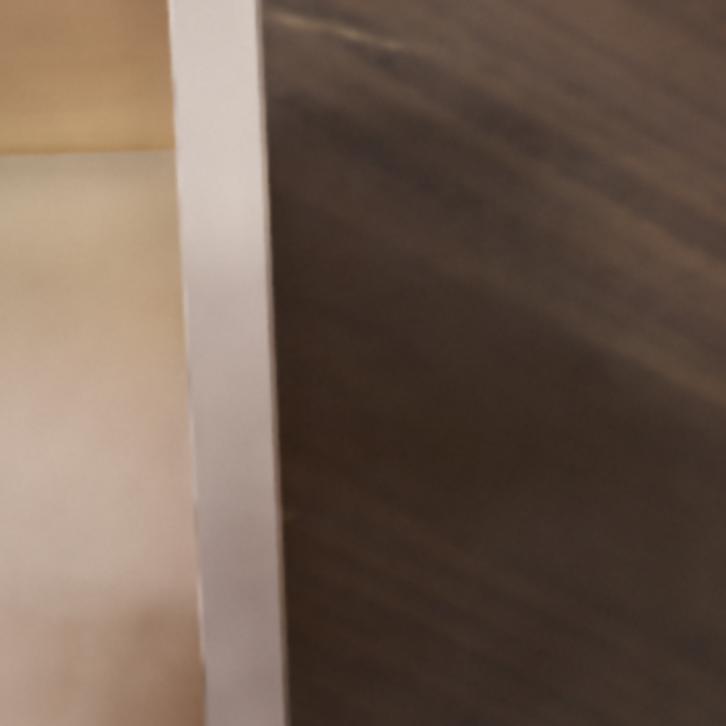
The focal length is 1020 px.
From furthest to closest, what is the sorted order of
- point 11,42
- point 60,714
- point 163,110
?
point 60,714
point 163,110
point 11,42

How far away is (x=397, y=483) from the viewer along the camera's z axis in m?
0.155

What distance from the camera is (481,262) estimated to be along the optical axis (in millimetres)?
157

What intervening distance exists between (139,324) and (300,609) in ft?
0.162

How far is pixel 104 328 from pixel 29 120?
0.110ft

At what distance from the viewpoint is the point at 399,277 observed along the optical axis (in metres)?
0.155

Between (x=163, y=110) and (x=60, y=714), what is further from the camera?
(x=60, y=714)

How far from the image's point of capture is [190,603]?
0.149 m

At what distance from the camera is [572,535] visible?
15.9cm

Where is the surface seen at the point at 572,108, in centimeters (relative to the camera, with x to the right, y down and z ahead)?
(3.0, -3.7, 15.8)

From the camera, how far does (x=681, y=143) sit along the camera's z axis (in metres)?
0.160

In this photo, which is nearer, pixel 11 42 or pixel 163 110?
pixel 11 42

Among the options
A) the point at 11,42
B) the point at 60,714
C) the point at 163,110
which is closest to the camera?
the point at 11,42

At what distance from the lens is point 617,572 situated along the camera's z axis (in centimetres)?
16.0

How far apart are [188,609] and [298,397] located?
0.118ft

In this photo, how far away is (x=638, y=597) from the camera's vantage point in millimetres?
161

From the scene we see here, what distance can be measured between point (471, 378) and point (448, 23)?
5.2 cm

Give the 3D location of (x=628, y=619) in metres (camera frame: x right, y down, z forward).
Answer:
(0.041, 0.040, 0.160)

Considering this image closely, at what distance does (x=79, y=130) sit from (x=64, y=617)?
0.070 meters

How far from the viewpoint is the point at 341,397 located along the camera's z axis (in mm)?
154

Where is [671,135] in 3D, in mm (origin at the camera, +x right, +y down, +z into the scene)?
(45, -33, 160)
